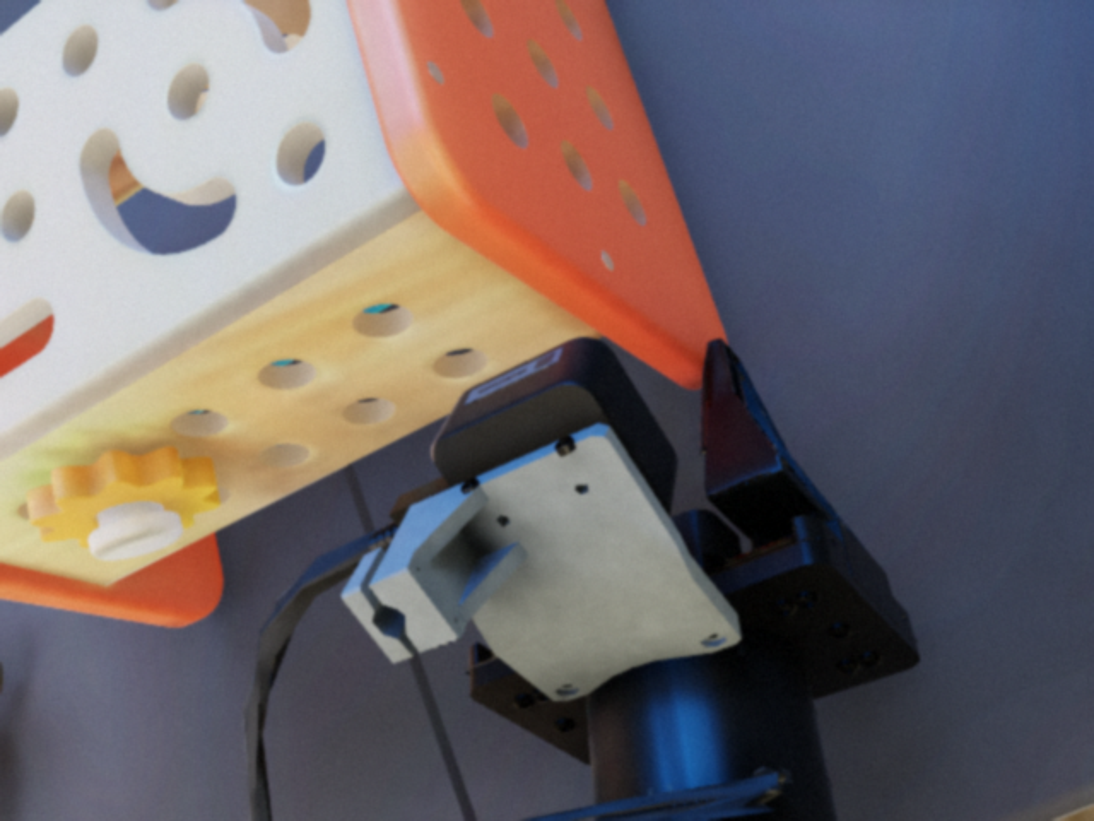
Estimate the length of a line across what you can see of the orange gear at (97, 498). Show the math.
Real size ≈ 5.2 cm
Edges: (29, 511), (215, 476)
Apparent size = √((215 − 29)² + (511 − 476)²) = 189 px
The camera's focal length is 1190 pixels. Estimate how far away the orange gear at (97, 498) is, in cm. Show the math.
Distance = focal length × real size / apparent size = 1190 × 5.2 / 189 = 32.7 cm
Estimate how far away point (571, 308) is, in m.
0.312
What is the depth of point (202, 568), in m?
0.477
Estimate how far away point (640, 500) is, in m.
0.246
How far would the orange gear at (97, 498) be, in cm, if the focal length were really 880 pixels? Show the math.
Distance = focal length × real size / apparent size = 880 × 5.2 / 189 = 24.2 cm
